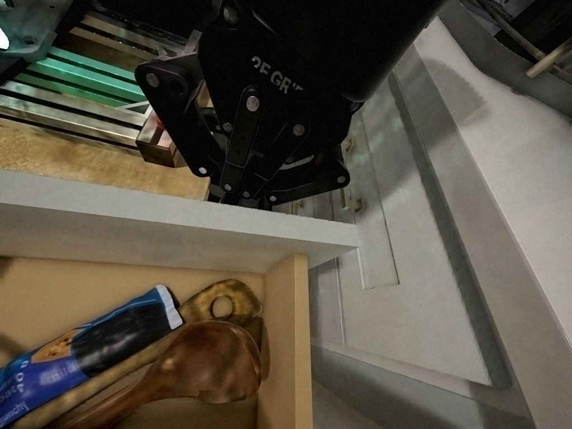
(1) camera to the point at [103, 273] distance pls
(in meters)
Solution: 0.214 m.
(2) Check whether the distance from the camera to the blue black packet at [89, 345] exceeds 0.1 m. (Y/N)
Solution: Y.
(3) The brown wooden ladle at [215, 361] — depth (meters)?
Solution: 0.204 m.
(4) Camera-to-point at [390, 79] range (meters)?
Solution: 0.302 m.
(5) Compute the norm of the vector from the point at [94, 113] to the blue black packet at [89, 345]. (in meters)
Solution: 0.252 m.
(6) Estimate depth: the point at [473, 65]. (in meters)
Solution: 0.283 m.
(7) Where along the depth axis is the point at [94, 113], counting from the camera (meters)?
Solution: 0.238 m.
